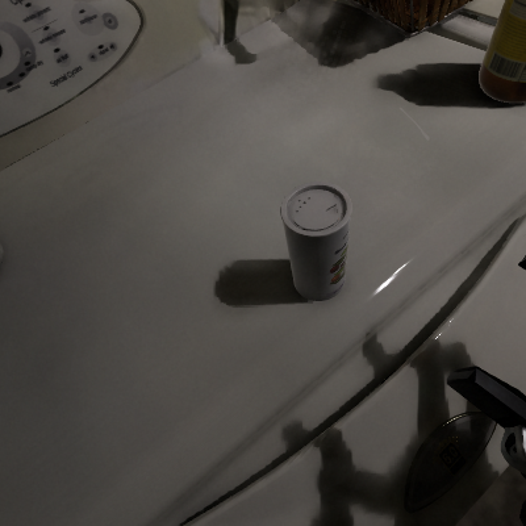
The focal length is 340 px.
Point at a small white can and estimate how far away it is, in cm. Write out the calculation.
Position in the image: (307, 259)
Opposite edges: (290, 262), (347, 258)
Apparent span = √((347 − 290)² + (262 − 258)²) = 57 px
Physical span ≈ 3.7 cm
Distance from the camera = focal length × physical span / apparent span = 340 × 3.7 / 57 = 22.1 cm
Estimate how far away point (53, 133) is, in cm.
43.6
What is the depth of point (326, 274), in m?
0.226
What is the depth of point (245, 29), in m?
0.500
